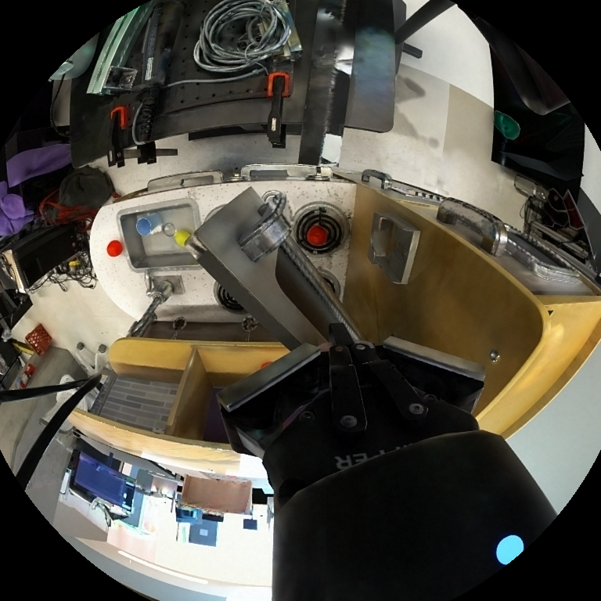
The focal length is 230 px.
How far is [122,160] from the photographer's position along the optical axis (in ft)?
0.802

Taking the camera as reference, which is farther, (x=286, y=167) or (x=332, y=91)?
(x=286, y=167)

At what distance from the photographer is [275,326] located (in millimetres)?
130

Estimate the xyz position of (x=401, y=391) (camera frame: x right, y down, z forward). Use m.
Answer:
(0.039, 0.035, 0.079)

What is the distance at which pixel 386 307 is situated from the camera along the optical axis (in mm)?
333

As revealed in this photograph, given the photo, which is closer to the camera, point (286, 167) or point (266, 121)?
point (266, 121)

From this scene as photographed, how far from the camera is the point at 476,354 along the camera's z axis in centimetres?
14.0

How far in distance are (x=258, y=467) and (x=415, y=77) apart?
1.448 m

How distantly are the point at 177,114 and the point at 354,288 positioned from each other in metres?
0.483

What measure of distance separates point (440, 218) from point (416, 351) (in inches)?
8.14

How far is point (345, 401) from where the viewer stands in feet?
0.253

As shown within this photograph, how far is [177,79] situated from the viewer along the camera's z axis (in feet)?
0.635

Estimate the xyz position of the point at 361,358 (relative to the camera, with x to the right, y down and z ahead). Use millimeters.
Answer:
(31, 30, 112)

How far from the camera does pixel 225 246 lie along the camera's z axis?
4.65 inches

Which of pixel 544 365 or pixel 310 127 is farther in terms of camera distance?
pixel 310 127

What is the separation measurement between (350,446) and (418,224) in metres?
0.240

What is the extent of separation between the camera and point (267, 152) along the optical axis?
853 millimetres

